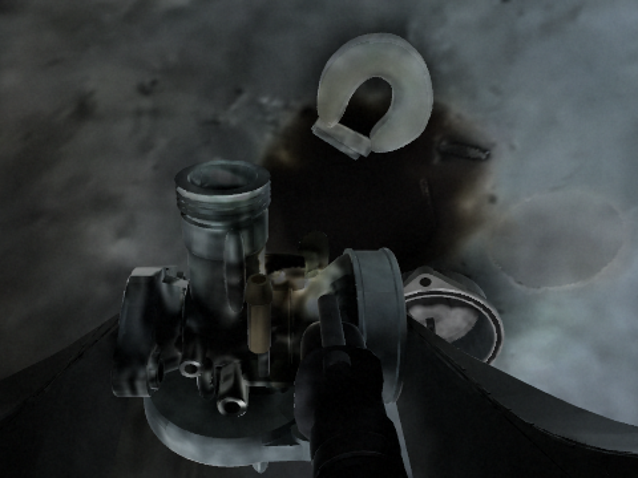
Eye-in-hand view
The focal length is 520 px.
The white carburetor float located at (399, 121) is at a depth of 7 inches.
